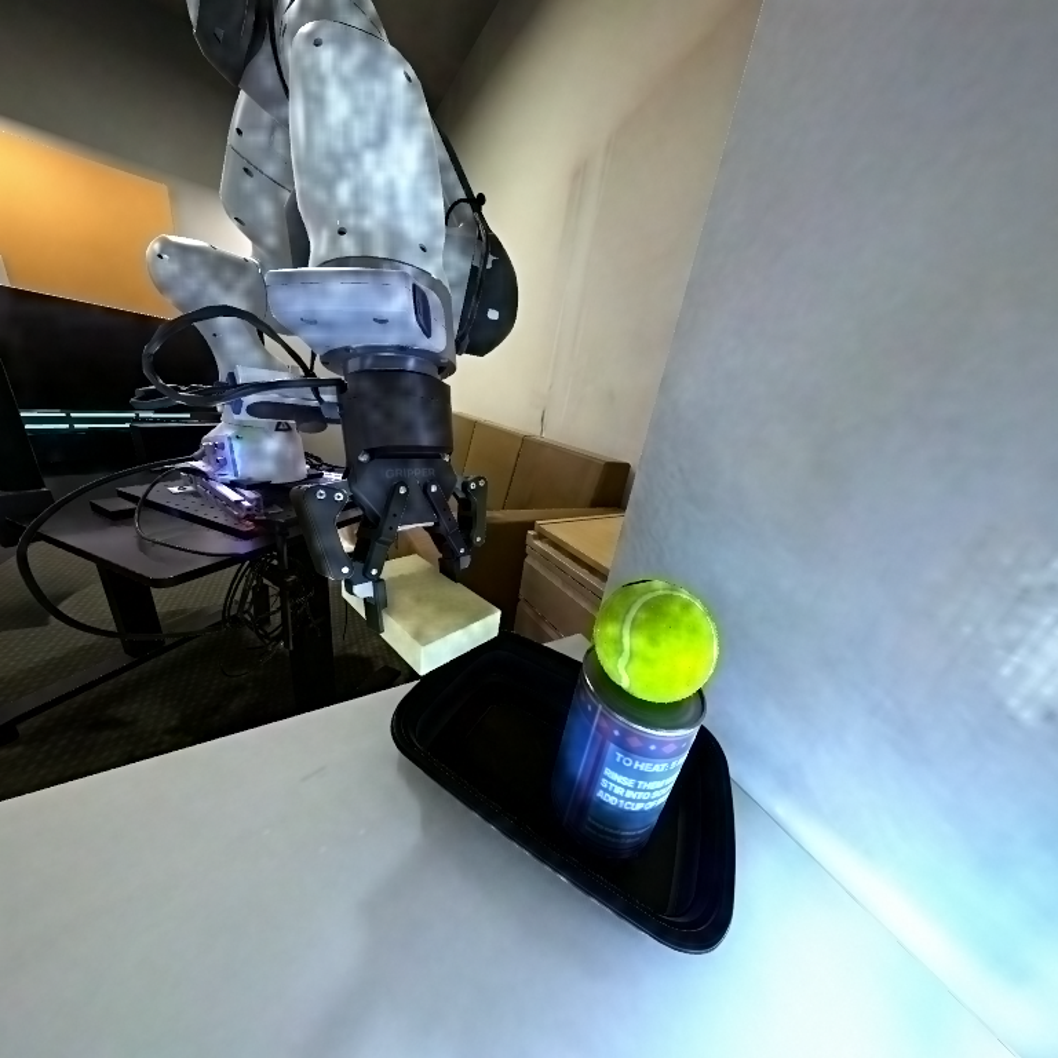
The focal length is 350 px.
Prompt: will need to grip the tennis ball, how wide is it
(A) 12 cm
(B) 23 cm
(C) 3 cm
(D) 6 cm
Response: D

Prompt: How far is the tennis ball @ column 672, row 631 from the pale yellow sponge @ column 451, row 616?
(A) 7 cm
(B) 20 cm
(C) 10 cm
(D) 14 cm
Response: D

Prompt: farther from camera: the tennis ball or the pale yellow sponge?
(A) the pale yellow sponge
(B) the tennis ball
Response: A

